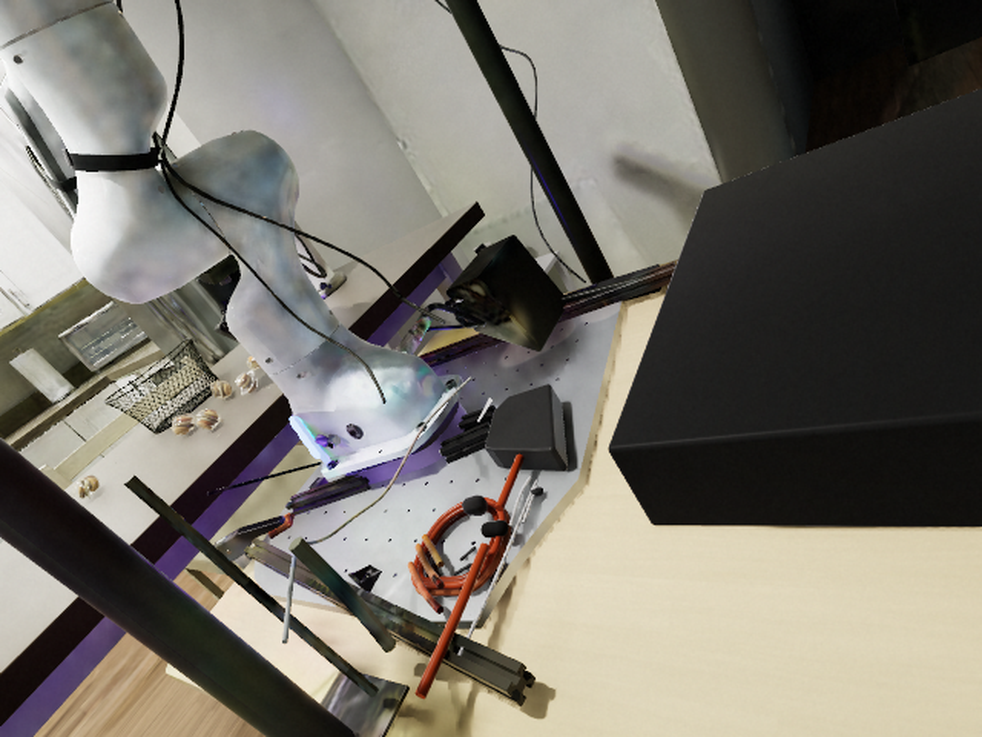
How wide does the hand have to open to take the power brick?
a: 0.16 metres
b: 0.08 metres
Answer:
b: 0.08 metres
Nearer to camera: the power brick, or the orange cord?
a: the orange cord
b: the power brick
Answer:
a: the orange cord
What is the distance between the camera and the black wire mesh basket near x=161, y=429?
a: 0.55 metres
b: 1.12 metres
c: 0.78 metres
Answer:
b: 1.12 metres
